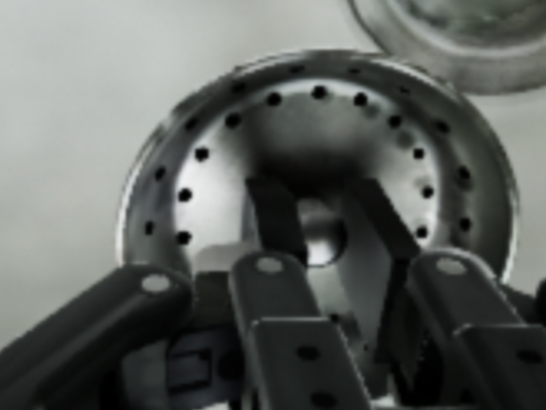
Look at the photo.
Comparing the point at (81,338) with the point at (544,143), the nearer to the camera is the point at (81,338).
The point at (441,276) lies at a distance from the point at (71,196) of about 17 cm.
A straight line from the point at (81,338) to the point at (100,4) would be 16 cm long.
